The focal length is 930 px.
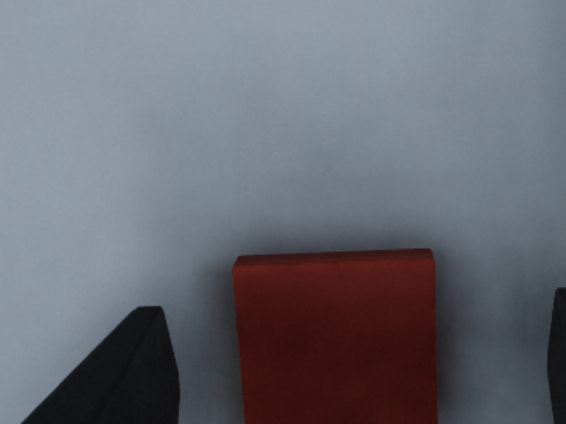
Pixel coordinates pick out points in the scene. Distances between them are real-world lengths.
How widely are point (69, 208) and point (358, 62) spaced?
0.041m

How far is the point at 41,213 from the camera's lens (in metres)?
0.124

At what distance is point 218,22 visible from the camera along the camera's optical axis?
0.115 m

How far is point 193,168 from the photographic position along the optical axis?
0.396 ft

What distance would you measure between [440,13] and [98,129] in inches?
1.76

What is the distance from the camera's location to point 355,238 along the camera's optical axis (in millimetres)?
122

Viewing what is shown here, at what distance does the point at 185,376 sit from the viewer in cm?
12.9

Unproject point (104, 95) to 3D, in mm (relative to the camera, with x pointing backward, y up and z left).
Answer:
(-119, 14, 21)

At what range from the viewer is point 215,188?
12.1 cm

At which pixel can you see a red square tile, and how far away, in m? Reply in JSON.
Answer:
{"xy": [316, 322], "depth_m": 0.121}

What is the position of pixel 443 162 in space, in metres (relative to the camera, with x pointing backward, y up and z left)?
(-0.118, 0.006, -0.021)

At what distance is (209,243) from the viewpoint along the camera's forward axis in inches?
4.87

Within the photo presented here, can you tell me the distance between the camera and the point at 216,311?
0.126 meters
